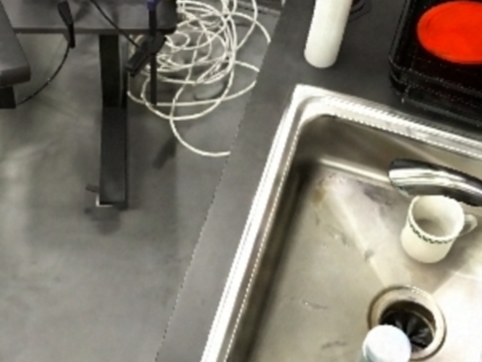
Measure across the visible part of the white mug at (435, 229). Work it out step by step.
Actual size ≈ 8.1 cm
Edge pixels: (411, 205), (451, 245)
Size in pixels = √((451 − 411)² + (245 − 205)²) = 57 px
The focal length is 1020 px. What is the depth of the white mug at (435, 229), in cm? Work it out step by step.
Depth = focal length × actual size ÷ size in pixels = 1020 × 8.1 ÷ 57 = 144.9 cm
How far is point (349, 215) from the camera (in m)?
1.61
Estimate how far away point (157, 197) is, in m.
2.46
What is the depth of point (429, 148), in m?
1.56
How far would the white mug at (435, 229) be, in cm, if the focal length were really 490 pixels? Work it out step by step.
Depth = focal length × actual size ÷ size in pixels = 490 × 8.1 ÷ 57 = 69.6 cm
